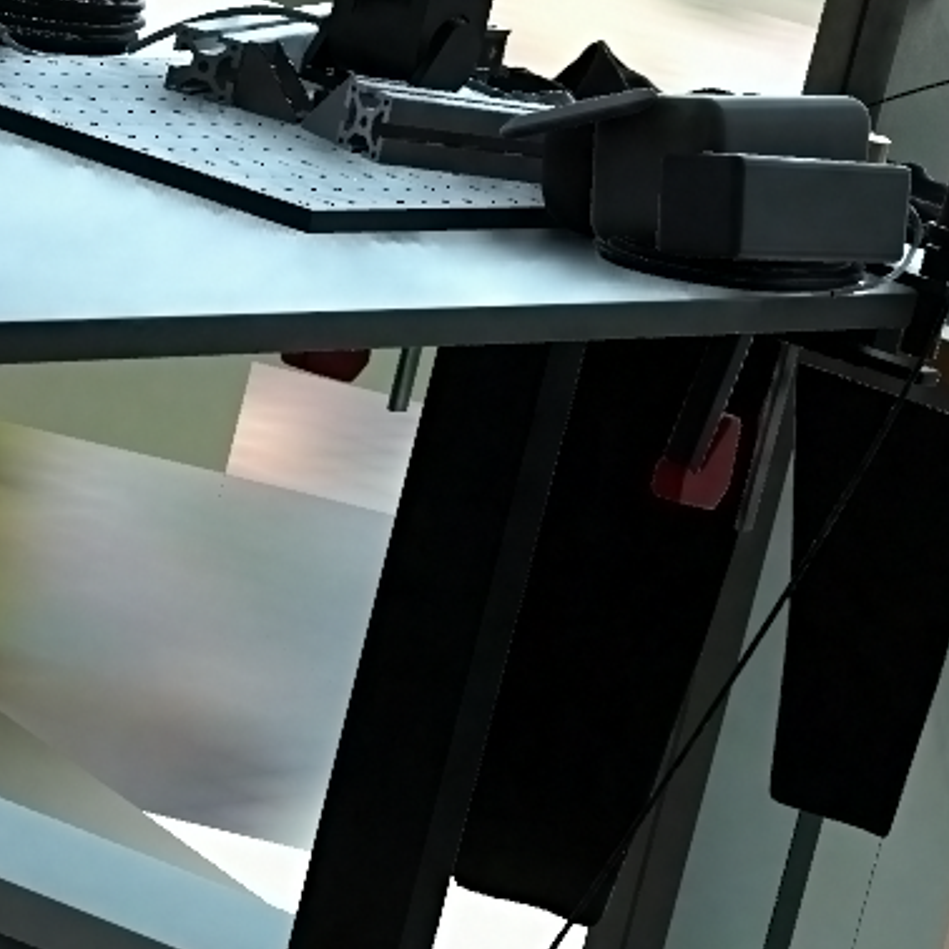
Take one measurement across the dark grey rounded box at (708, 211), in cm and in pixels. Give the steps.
True span ≈ 10.6 cm
Endpoints: (706, 285), (713, 95)
Span in the image = √((713 - 706)² + (285 - 95)²) = 190 px
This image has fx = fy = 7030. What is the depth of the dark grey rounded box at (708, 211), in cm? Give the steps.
Distance = focal length · true span / span in the image = 7030 · 10.6 / 190 = 392.2 cm
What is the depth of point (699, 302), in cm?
385.9
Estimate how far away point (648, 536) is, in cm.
440.2
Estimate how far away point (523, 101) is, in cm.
418.6
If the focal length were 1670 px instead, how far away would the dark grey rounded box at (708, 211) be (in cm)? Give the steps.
Distance = focal length · true span / span in the image = 1670 · 10.6 / 190 = 93.2 cm
